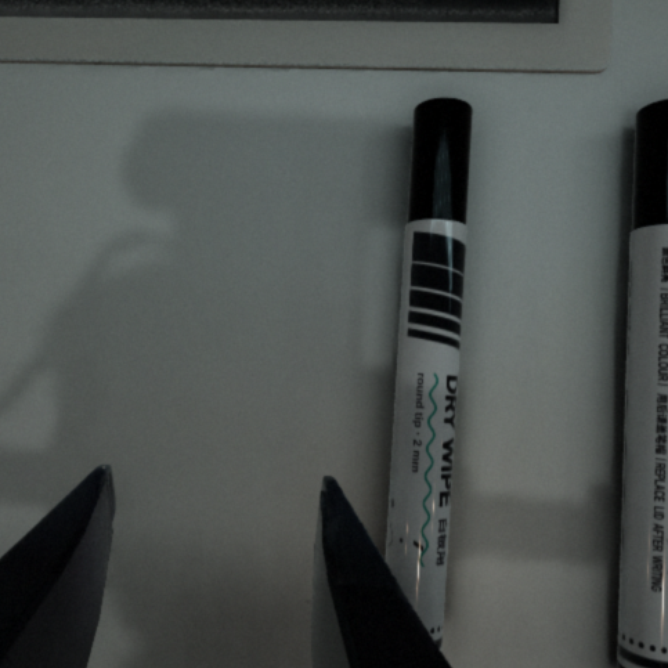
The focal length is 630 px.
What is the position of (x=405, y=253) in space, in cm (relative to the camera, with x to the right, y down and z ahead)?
(1.8, -2.0, 16.2)

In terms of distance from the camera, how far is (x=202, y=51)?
0.18 metres

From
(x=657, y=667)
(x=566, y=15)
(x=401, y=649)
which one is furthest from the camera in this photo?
(x=566, y=15)

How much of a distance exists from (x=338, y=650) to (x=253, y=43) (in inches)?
6.25

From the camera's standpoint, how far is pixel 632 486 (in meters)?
0.15

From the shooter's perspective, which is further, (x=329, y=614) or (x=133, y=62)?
(x=133, y=62)

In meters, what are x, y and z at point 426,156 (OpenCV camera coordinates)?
(0.023, -0.044, 0.159)

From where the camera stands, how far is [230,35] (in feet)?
0.58

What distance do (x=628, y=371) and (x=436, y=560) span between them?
2.64 inches

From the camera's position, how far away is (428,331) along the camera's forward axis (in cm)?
15.5

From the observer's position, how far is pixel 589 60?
0.17 m

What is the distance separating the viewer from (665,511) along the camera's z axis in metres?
0.15

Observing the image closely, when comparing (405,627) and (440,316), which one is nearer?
(405,627)

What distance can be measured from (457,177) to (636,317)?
56mm

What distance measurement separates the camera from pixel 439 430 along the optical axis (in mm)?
153

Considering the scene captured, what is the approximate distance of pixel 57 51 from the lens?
17.8cm

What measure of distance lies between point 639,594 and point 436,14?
15.9 centimetres
